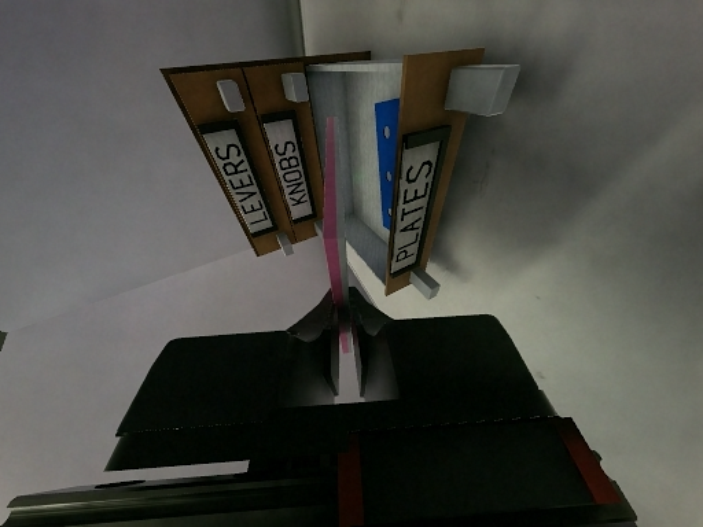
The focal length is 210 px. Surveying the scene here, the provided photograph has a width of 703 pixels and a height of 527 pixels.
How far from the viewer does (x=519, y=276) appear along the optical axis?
18.2 centimetres

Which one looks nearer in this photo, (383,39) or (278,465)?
(278,465)

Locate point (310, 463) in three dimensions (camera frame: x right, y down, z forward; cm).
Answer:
(-1.2, 5.8, 6.1)

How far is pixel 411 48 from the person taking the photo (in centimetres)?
19.2

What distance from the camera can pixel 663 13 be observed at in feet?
0.284

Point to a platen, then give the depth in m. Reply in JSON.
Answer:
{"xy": [332, 242], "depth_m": 0.074}

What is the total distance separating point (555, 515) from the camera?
26mm

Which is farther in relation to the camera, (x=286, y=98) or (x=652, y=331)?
(x=286, y=98)

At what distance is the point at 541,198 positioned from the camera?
0.147 meters

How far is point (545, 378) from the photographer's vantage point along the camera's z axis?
0.196 metres

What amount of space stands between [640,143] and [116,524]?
0.687ft

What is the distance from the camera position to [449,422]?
27 mm

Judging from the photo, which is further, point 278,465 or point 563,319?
point 563,319

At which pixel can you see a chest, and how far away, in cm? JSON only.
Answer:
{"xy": [456, 92], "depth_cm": 12.4}

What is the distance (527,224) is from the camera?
0.528ft

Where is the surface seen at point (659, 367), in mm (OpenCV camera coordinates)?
(186, 62, 126)

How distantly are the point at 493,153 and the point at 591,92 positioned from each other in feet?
0.181

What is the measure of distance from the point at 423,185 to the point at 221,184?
0.734ft
